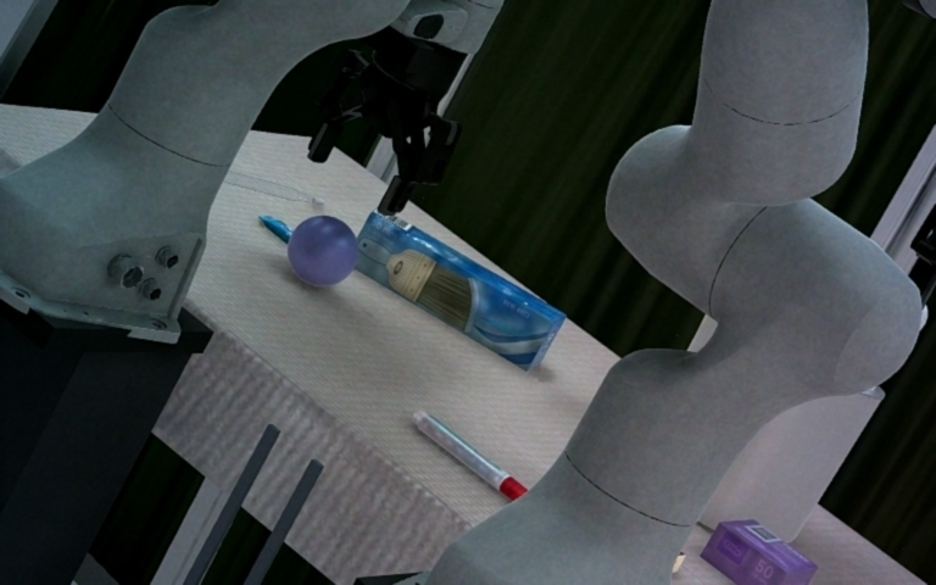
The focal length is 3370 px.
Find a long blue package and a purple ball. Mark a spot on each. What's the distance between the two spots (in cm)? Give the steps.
Long blue package: pixel (394, 243), depth ≈ 312.0 cm
Purple ball: pixel (333, 255), depth ≈ 299.1 cm
Gap in the image plane ≈ 5.3 cm
Depth gap = 312.0 - 299.1 = 12.9 cm
Total distance = √(gap in the image plane² + depth gap²) = √(5.3² + 12.9²) = 13.9 cm
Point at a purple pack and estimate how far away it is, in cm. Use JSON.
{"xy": [735, 557], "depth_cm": 286.2}
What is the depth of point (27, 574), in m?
2.747
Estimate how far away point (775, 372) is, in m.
2.339
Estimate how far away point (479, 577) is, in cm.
236.5
